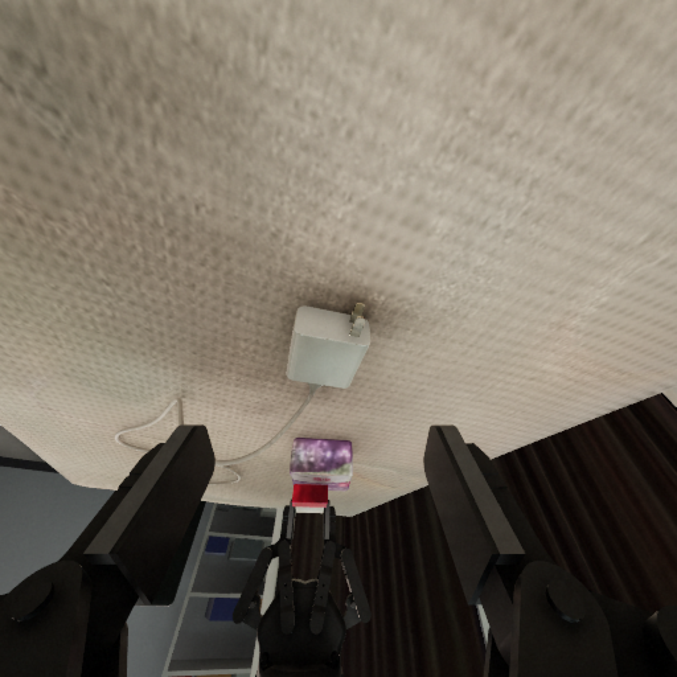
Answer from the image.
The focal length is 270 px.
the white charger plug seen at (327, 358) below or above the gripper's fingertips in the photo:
above
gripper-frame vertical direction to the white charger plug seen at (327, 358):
down
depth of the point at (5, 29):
94 mm
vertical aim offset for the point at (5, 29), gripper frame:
128 mm up
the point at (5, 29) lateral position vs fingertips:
110 mm left
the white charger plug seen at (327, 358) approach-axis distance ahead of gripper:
86 mm
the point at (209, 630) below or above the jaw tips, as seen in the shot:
below
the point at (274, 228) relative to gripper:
28 mm left; 62 mm up; 87 mm forward
